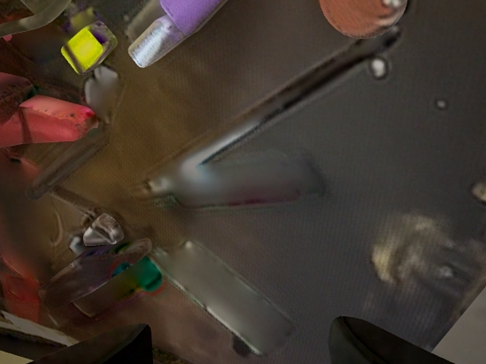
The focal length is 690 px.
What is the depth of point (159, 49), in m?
0.293
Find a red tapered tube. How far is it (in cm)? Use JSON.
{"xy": [33, 123], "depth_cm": 35.6}
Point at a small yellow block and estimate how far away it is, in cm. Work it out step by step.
Location: (93, 54)
Edges: (77, 33), (102, 61)
Span in pixels = √((102 - 77)² + (61 - 33)²) = 38 px
Physical span ≈ 1.8 cm
Distance from the camera = focal length · physical span / span in pixels = 690 · 1.8 / 38 = 32.7 cm
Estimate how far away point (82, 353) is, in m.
0.077
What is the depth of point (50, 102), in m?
0.356
